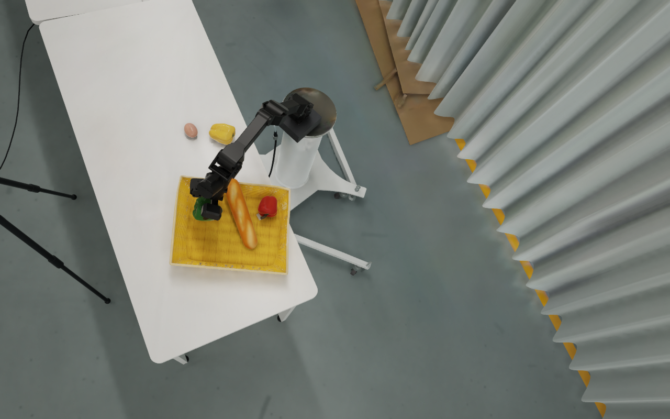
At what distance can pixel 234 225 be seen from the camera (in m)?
1.799

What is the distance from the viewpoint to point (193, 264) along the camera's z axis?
167.5 cm

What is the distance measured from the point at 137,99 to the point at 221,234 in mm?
635

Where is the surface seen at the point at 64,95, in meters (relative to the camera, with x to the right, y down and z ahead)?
(-1.011, -0.428, 1.854)

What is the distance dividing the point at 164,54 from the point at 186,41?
0.111 m

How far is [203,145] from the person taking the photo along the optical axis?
1.894m

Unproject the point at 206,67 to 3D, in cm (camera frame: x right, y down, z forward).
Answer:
(-52.1, -57.4, 201.1)

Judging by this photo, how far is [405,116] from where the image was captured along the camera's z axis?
3.098 m

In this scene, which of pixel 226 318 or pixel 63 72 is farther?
pixel 63 72

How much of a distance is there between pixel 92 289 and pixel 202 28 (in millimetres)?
1256

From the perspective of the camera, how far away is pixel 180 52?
2.013 meters

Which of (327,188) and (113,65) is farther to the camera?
(327,188)

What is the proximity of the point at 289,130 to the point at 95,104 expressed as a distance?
0.736 m

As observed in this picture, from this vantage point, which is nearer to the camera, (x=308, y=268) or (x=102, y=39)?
(x=308, y=268)

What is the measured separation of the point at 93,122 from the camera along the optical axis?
6.035ft

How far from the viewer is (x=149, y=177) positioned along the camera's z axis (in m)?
1.810

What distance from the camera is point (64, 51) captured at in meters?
1.915
